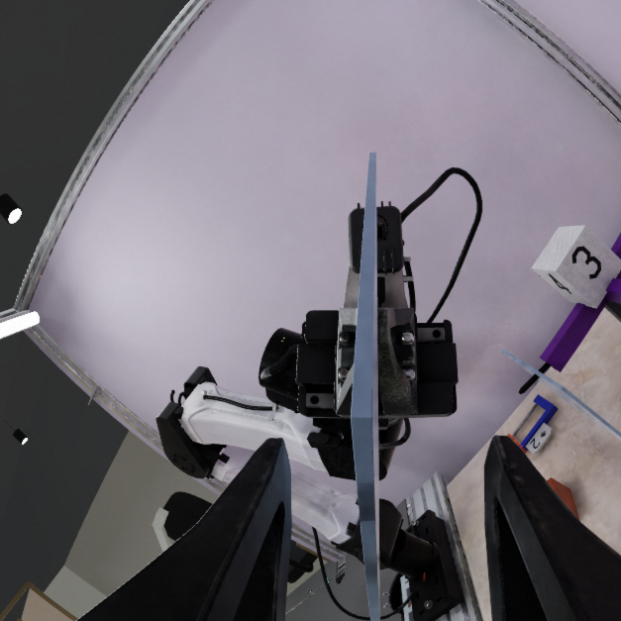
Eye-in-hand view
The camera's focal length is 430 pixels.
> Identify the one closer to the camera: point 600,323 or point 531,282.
point 600,323
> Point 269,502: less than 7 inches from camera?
yes
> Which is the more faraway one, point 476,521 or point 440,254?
point 440,254
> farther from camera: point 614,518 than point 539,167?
no
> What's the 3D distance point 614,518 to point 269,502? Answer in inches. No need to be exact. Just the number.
18
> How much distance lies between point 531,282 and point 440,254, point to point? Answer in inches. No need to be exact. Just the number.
7
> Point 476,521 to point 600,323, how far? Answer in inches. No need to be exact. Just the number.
14
